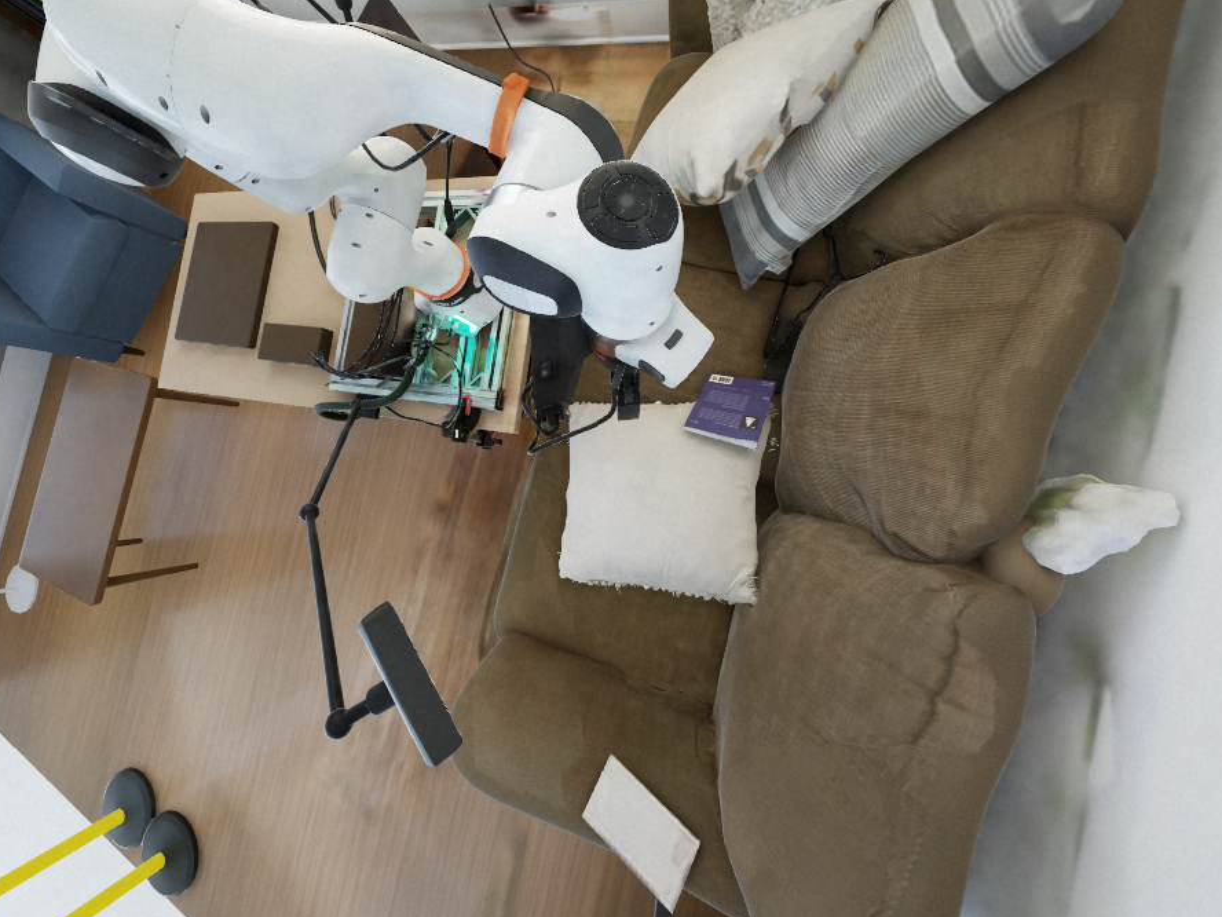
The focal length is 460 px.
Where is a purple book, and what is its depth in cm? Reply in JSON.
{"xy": [721, 408], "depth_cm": 104.2}
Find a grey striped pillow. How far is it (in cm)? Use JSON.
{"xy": [911, 97], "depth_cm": 75.9}
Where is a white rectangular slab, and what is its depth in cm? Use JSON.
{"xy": [669, 841], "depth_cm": 81.1}
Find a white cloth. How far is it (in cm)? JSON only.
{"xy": [1091, 530], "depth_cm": 59.4}
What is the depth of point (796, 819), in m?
0.689
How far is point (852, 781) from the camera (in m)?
0.663
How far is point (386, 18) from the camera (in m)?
1.669
